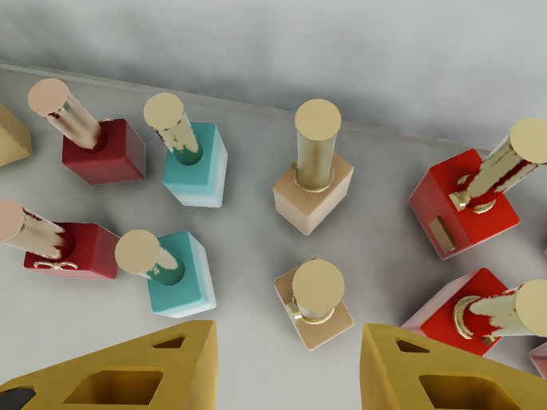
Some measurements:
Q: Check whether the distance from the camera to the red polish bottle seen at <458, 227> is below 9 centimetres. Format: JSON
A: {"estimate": false}
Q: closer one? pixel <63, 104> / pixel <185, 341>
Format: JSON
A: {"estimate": "pixel <185, 341>"}
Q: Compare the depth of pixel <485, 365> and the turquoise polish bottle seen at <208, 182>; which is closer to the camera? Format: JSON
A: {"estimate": "pixel <485, 365>"}
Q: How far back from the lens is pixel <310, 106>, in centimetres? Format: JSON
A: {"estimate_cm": 15.1}
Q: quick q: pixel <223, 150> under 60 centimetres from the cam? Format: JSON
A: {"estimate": true}
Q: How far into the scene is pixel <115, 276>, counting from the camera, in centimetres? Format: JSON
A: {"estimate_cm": 23.0}
